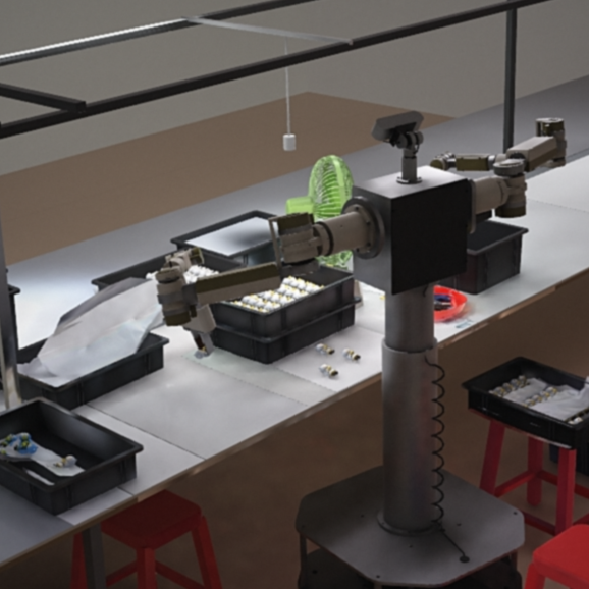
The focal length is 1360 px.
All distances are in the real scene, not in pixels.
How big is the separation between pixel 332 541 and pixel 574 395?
100.3 centimetres

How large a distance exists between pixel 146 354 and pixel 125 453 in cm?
66.6

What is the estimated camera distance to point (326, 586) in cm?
409.0

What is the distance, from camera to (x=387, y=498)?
395.8 centimetres

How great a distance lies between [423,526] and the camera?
12.980 feet

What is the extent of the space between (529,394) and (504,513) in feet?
1.733

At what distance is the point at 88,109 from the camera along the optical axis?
3.326 metres

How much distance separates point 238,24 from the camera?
4267 millimetres

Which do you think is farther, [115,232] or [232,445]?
[115,232]

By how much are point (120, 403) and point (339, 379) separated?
0.647 metres

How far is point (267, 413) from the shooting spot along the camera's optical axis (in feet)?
12.614

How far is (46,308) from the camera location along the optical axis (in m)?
4.647

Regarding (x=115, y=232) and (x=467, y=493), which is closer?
(x=467, y=493)

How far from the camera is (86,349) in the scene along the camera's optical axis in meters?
4.173

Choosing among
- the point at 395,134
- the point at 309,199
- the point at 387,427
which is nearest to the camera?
the point at 395,134

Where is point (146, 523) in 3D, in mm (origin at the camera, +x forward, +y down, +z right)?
(3904, 656, -425)

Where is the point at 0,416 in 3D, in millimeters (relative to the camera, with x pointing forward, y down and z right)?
(3682, 329, -795)
